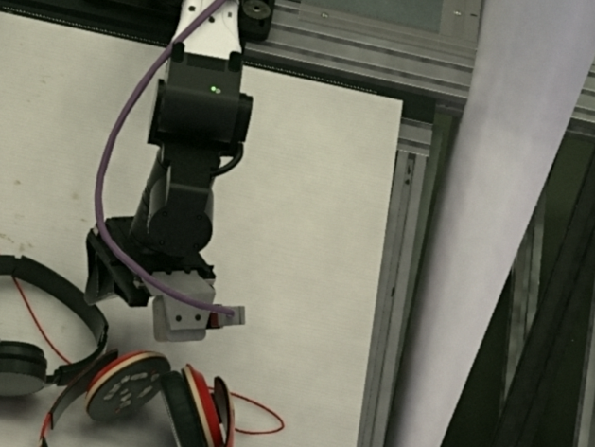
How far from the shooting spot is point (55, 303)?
3255 mm

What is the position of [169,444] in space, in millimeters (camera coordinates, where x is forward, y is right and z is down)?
(3158, -117, 202)

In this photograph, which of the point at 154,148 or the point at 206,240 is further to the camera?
the point at 154,148

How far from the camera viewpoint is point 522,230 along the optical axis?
8.833 ft

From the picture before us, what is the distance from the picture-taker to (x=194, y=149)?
10.056 ft

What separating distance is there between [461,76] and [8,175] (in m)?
0.52

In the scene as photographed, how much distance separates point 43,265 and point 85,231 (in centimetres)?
9.2

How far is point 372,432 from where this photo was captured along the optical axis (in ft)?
10.64

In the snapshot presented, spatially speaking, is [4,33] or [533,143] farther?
[4,33]

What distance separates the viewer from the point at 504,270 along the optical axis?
8.984 ft

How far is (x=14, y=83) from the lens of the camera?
3456 mm

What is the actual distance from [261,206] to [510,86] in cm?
39.9

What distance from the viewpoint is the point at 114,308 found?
10.712ft

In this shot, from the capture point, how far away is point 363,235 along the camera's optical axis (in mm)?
3399

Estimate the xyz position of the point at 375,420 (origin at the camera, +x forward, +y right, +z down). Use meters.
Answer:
(3.246, 0.073, 0.186)

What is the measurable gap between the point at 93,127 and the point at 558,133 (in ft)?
2.94
